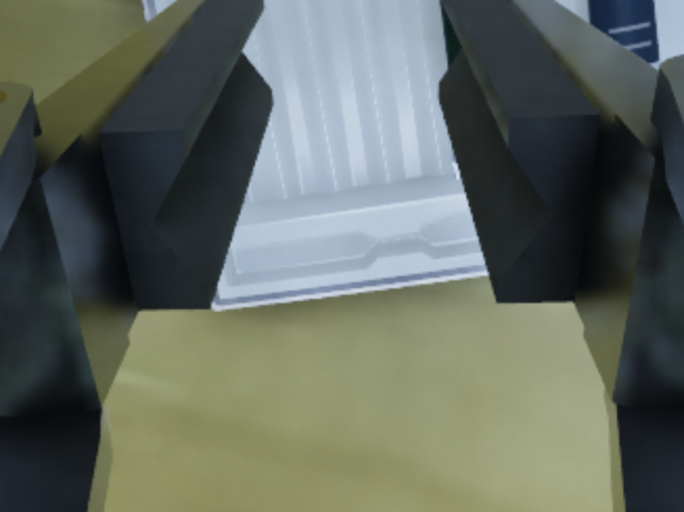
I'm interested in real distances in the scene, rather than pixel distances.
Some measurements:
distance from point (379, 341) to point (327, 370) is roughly 0.7 inches
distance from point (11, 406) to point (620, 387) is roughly 2.0 inches
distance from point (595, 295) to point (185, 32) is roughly 2.4 inches
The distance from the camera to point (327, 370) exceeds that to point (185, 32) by 4.5 inches.
